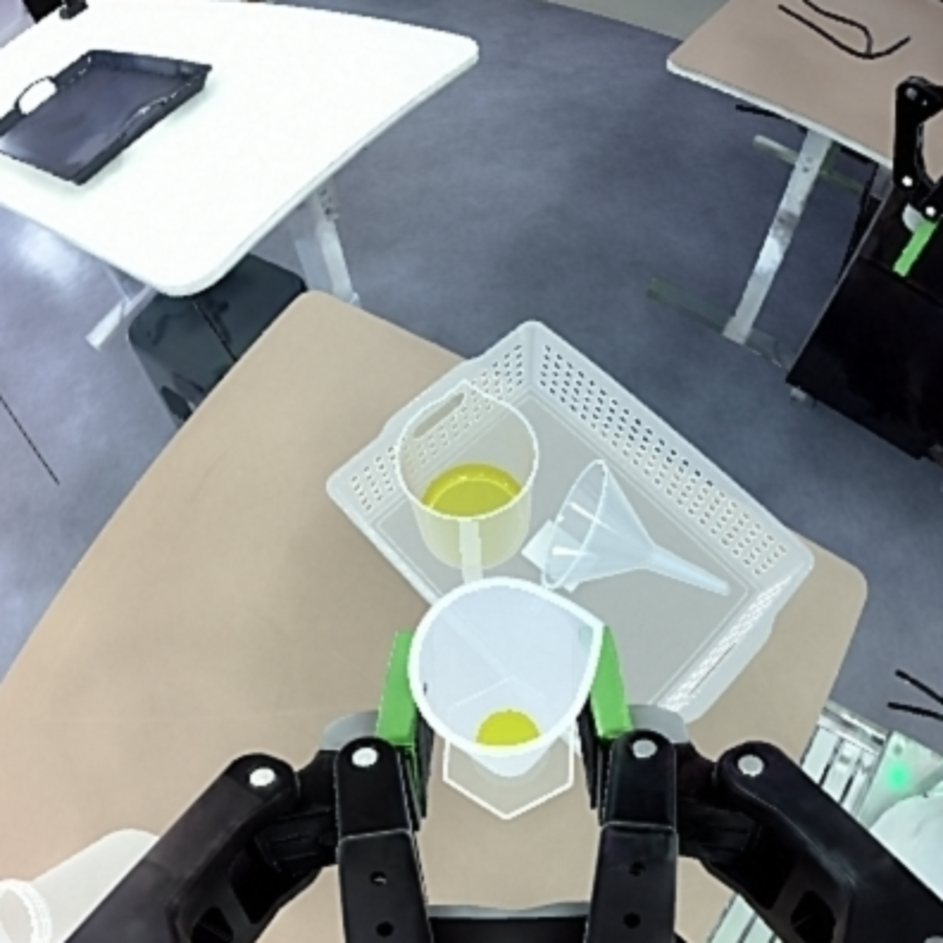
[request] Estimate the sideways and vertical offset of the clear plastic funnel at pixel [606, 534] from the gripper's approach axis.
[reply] 0.069 m to the right / 0.096 m down
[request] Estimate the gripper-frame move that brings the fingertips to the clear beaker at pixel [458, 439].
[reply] 0.030 m to the left / 0.055 m down / 0.338 m forward
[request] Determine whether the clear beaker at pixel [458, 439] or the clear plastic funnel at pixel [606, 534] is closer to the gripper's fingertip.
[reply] the clear plastic funnel
